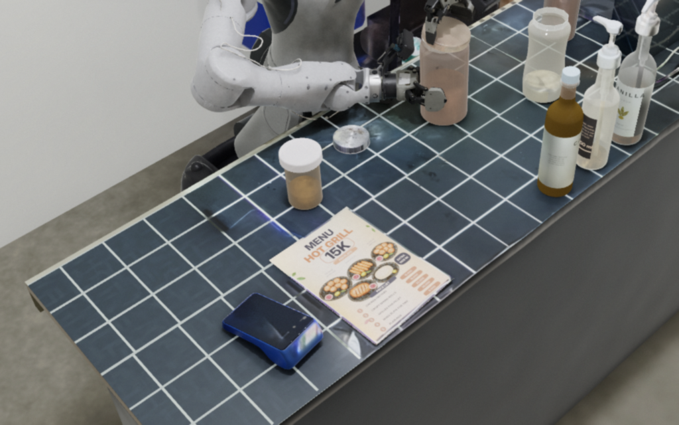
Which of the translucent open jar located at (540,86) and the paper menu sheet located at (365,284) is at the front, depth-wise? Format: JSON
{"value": "paper menu sheet"}
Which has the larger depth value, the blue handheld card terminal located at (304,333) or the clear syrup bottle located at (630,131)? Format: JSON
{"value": "clear syrup bottle"}
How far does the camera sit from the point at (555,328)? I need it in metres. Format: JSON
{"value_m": 2.19}
